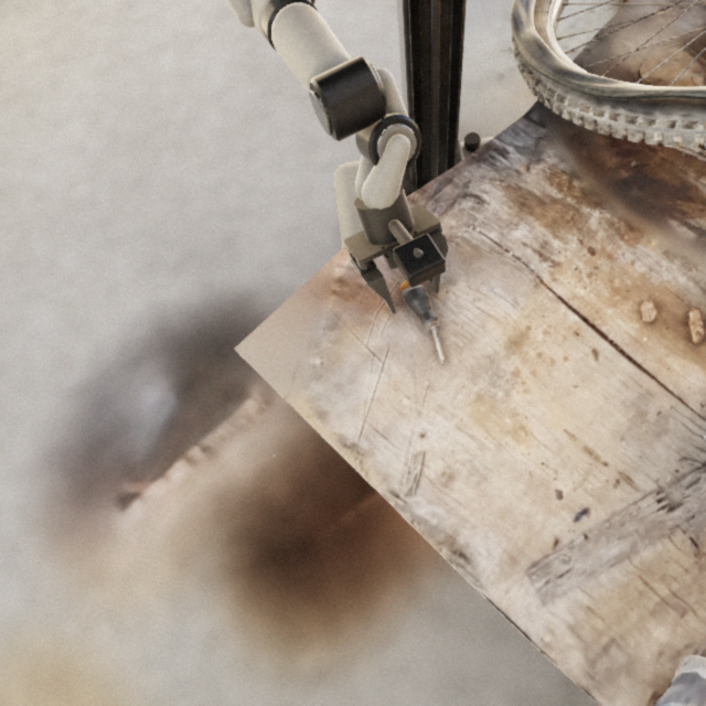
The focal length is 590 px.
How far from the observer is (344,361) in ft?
2.44

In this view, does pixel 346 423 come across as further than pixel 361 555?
No

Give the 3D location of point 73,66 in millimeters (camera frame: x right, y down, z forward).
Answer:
(-965, -988, 2052)

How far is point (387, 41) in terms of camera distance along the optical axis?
1.92 metres

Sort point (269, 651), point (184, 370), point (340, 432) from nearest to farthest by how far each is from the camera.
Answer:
point (340, 432), point (269, 651), point (184, 370)

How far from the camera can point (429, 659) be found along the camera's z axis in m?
1.29

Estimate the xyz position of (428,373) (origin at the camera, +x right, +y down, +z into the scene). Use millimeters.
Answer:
(92, 25, 723)

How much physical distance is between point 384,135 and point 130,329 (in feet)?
4.16

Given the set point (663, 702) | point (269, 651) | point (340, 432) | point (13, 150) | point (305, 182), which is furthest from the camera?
point (13, 150)

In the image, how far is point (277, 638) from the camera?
134.4 cm

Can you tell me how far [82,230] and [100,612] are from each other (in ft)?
3.57

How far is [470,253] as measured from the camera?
766mm

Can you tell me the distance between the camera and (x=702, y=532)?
24.95 inches

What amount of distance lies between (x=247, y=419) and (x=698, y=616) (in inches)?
44.05

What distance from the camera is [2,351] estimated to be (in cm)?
169.3

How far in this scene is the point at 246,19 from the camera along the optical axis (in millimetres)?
689

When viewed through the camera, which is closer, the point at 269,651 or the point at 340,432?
the point at 340,432

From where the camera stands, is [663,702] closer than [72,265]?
Yes

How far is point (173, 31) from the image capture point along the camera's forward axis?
2.05 m

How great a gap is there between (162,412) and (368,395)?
1.00 metres

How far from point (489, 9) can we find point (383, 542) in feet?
5.48

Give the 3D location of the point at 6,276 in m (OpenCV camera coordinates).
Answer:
(-1.040, -0.230, 1.782)

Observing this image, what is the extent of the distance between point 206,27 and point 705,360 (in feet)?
6.48
